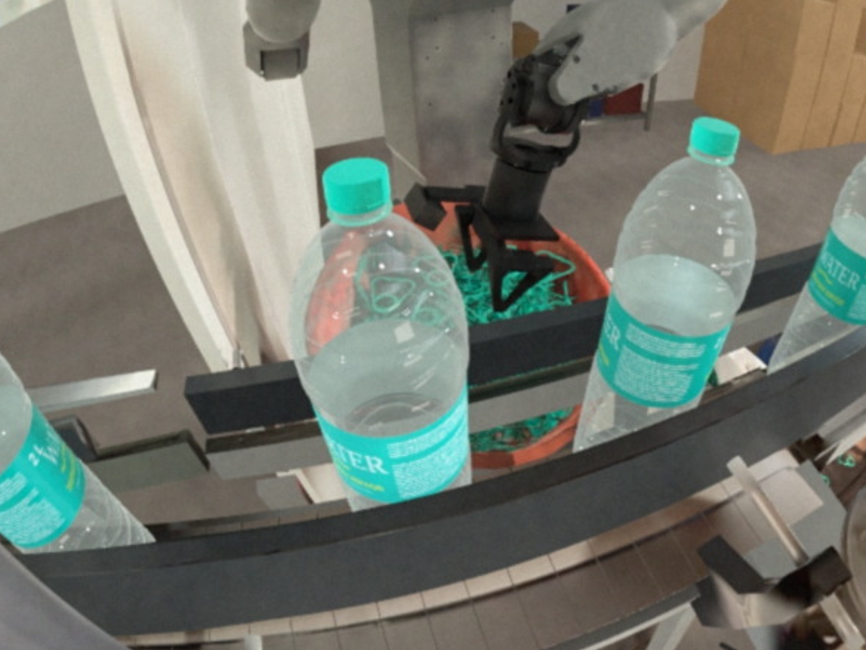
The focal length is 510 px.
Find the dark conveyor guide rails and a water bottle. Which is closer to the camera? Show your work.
Dark conveyor guide rails: at (561, 518), depth ≈ 31.3 cm
Water bottle: at (379, 373), depth ≈ 21.9 cm
Depths: 21.9 < 31.3
Closer: water bottle
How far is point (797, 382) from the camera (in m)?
0.332
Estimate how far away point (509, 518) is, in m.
0.287
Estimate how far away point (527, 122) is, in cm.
43.2
